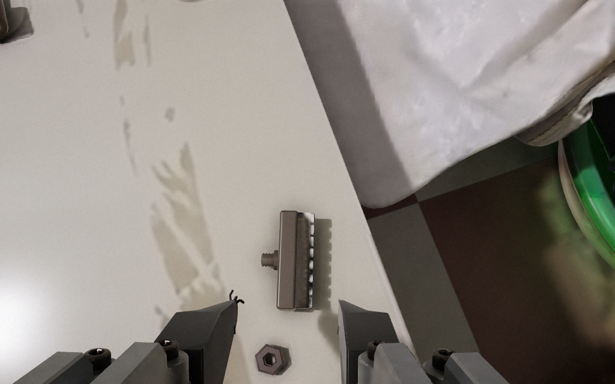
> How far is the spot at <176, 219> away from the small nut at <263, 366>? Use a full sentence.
The segment joining the spot at <176, 219> and the small nut at <263, 366> has a length of 7.3 centimeters.
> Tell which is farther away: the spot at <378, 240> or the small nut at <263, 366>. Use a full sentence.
Given the spot at <378, 240> and the small nut at <263, 366>, the farther one from the lens is the spot at <378, 240>.
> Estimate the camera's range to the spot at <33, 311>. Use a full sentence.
Along the camera's viewing axis, the spot at <33, 311> is 21.5 centimeters out.
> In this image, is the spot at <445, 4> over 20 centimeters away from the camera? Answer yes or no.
Yes
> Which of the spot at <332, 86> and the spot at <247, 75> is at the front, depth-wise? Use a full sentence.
When the spot at <332, 86> and the spot at <247, 75> are compared by distance to the camera, the closer is the spot at <247, 75>.
